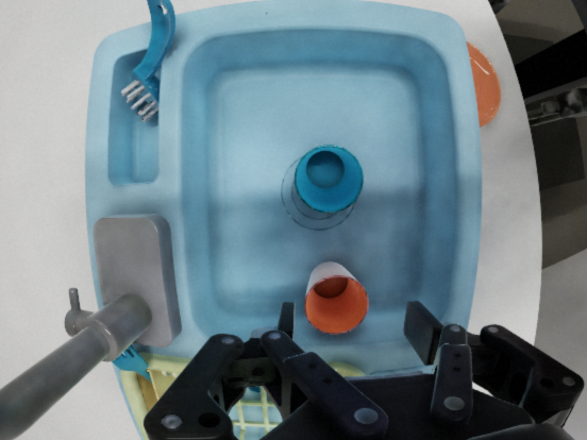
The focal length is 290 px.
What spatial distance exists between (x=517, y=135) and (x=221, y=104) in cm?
30.4

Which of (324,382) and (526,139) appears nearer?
(324,382)

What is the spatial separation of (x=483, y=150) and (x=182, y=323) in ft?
1.01

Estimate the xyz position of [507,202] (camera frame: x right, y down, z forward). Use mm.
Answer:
(230, -17, 253)

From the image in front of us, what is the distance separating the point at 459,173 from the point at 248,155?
0.490 ft

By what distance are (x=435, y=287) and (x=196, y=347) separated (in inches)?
6.65

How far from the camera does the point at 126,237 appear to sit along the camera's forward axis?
0.492ft

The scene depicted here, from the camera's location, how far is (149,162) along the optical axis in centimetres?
19.2

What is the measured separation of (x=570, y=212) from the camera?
0.89 metres

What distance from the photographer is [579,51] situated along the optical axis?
0.753ft

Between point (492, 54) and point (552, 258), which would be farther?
point (552, 258)

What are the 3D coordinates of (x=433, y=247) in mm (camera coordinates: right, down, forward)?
(100, 20, 192)

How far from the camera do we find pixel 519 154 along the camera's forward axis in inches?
9.72

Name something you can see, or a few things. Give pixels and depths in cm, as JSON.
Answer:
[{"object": "grey toy faucet", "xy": [124, 317], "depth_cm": 13.0}, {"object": "blue brush", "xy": [162, 30], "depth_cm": 14.1}, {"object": "orange small cup", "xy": [328, 283], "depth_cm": 22.2}, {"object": "blue small cup", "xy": [329, 178], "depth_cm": 21.5}]

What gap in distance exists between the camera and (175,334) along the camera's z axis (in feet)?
0.53

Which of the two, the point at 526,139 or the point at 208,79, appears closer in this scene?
the point at 208,79

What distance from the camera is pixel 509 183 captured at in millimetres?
251

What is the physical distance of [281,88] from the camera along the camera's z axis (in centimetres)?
20.8
